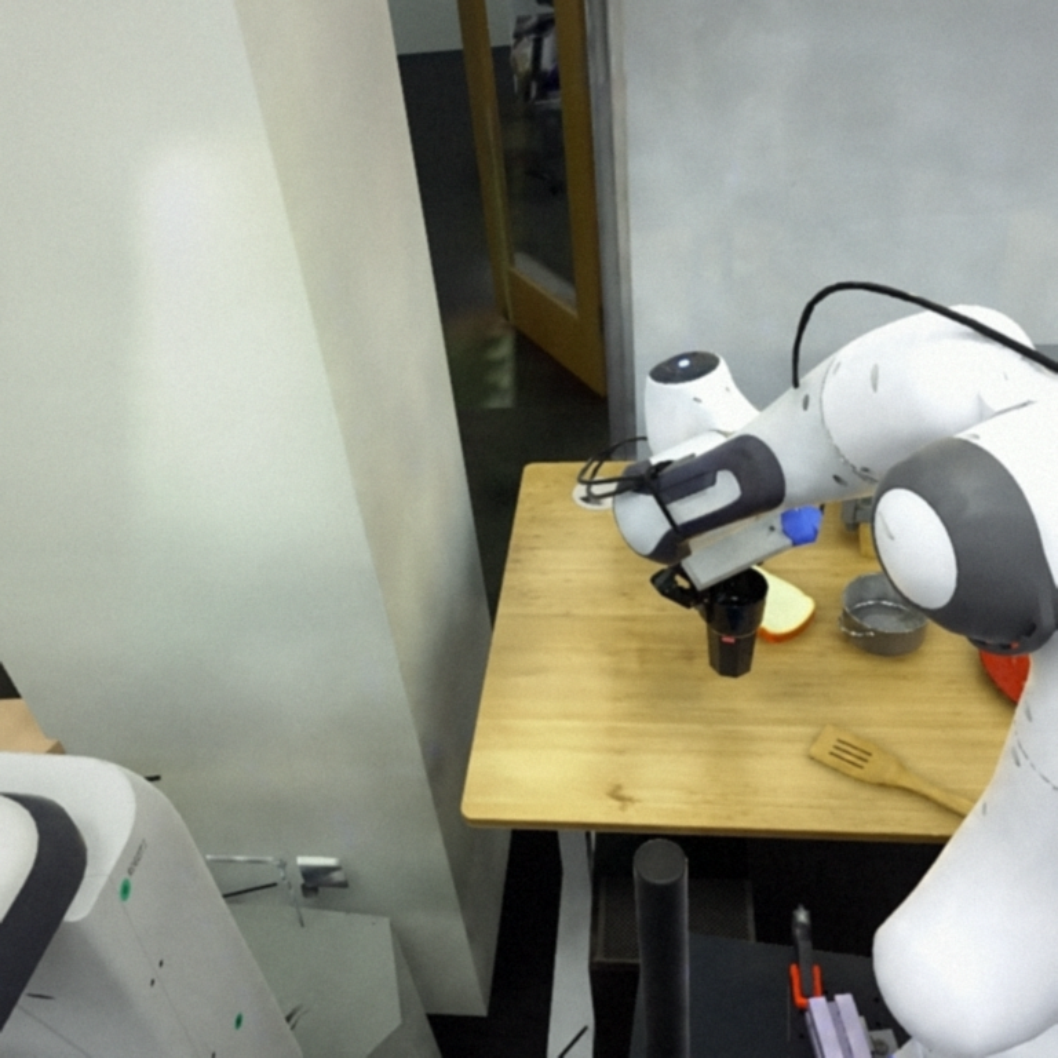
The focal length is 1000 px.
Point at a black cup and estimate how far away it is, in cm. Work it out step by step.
Pixel: (730, 616)
Edges: (712, 617), (760, 626)
Apparent size = √((760 − 712)² + (626 − 617)²) = 49 px
True size ≈ 6.1 cm
Depth = focal length × true size / apparent size = 1000 × 6.1 / 49 = 124.5 cm
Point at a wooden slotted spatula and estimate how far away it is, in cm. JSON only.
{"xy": [887, 768], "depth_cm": 120.8}
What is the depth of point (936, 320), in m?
0.599
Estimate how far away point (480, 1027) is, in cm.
181.4
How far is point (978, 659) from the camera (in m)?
1.340
